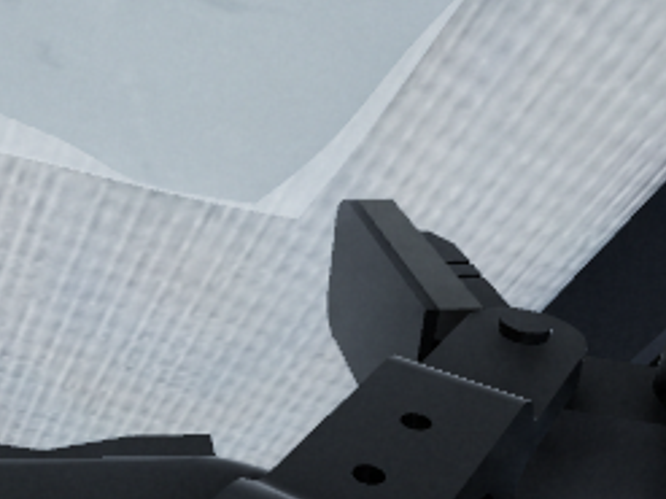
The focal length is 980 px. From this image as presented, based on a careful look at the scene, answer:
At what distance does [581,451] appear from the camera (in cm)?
11.2

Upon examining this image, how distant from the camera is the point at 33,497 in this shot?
0.257 ft

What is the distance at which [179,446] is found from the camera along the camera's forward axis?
89mm

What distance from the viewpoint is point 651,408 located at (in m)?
0.11

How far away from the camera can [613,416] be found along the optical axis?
110 millimetres

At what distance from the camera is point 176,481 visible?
3.28 inches

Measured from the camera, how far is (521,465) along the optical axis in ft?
0.32

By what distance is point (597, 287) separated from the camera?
0.52m
